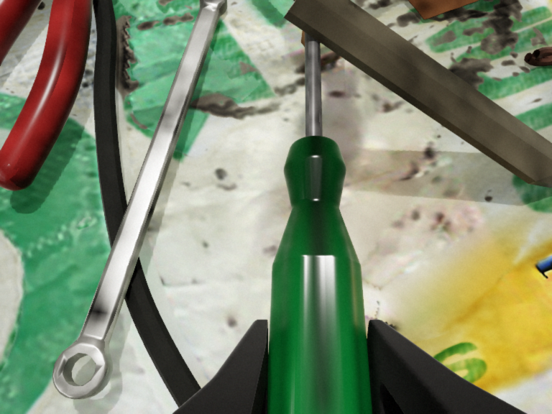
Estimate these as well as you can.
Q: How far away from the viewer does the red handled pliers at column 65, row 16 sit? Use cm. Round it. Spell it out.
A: Nineteen centimetres.
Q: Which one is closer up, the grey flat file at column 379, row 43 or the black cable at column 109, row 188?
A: The grey flat file.
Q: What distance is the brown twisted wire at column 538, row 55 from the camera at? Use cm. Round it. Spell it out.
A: Twenty-one centimetres.
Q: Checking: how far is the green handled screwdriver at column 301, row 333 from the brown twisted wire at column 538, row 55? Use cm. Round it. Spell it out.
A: Twenty centimetres.
